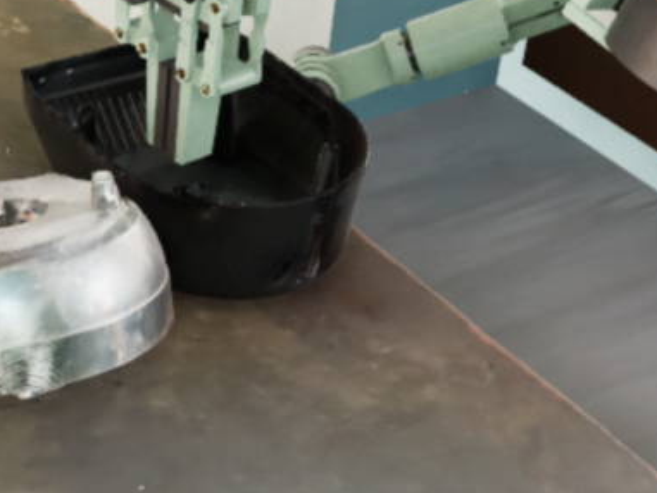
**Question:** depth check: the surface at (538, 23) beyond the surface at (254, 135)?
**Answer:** yes

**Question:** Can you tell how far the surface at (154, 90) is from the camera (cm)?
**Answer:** 90.6 cm

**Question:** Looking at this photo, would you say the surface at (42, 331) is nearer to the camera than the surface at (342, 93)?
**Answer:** yes

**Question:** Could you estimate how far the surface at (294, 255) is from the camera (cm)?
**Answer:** 89.2 cm

